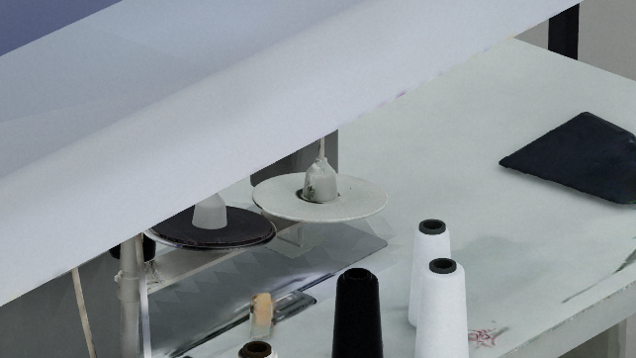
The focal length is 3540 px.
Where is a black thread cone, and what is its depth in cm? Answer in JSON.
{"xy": [361, 304], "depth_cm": 356.8}
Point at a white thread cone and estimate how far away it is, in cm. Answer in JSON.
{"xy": [445, 303], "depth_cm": 359.2}
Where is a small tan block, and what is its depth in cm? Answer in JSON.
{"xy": [260, 307], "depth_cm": 373.1}
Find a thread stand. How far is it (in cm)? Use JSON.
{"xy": [201, 224], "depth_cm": 325.5}
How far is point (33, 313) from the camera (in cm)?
350.7
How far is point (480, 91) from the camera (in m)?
4.240
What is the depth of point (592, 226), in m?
3.924
